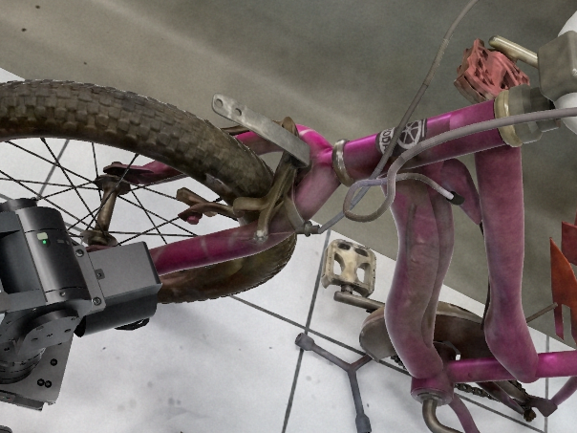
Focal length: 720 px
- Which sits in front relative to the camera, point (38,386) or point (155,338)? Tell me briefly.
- That would be point (38,386).
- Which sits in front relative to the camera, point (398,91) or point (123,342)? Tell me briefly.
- That would be point (123,342).
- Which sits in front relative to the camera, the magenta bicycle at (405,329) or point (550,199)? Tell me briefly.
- That would be the magenta bicycle at (405,329).
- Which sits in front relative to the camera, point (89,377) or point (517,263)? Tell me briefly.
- That would be point (517,263).
